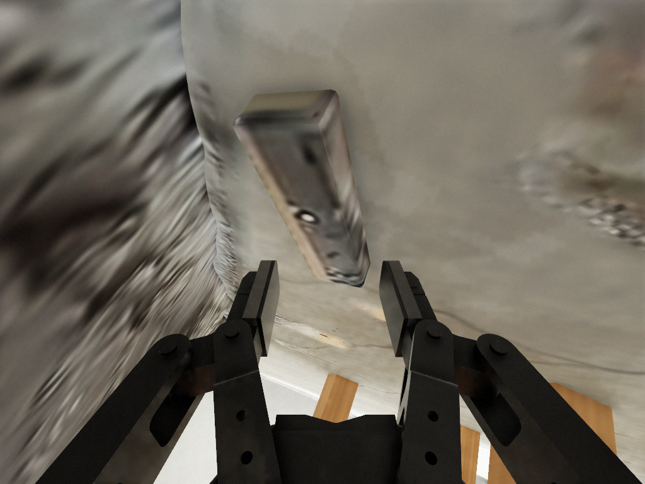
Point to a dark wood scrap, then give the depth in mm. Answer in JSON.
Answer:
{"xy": [291, 139], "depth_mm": 82}

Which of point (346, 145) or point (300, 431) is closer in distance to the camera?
point (300, 431)

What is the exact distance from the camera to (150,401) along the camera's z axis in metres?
0.075

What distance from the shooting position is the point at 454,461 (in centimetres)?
6.0

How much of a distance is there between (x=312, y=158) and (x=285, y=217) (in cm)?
3.9

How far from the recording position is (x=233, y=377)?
81mm

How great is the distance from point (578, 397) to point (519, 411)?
23.7 centimetres

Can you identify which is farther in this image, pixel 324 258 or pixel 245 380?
pixel 324 258

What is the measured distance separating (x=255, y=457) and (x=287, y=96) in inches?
3.69

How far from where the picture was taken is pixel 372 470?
6.4 cm

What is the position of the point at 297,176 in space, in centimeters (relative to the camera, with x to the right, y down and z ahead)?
(-0.8, -2.2, 9.5)

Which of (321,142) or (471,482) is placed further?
(471,482)

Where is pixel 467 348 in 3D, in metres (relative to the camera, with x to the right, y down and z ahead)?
(0.048, 0.035, 0.095)

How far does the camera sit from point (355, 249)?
0.415 feet

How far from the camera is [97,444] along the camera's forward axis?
0.067m

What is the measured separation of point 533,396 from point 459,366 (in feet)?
0.063

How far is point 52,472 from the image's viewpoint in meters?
0.062

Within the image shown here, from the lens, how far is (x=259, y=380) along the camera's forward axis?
0.246 feet
